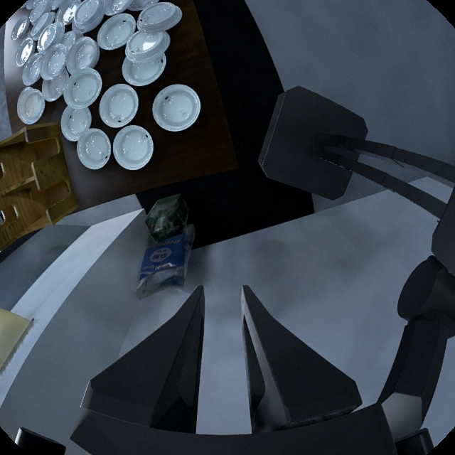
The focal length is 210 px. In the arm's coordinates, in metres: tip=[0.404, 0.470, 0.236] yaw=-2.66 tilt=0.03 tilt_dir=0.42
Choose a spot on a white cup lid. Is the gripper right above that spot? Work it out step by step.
White cup lid: at (146, 41)
Spot straight below the gripper: (229, 169)
Offset right in the image ≈ -0.154 m
Offset up in the image ≈ 0.268 m
Image right, in the arm's axes = (cos(yaw), sin(yaw)) = (cos(-2.66), sin(-2.66)) = (-0.886, -0.463)
Image up, in the arm's axes = (-sin(yaw), cos(yaw)) = (0.463, -0.886)
Move = offset right × image right + offset up × image up = -0.154 × (-0.886, -0.463) + 0.268 × (0.463, -0.886) = (0.261, -0.166) m
Goal = tip + move = (0.404, 0.470) + (0.261, -0.166) = (0.665, 0.304) m
Length of the move = √(0.261² + (-0.166)²) = 0.309 m
Lined up (within 0.02 m)? 0.309 ≥ 0.02, so no
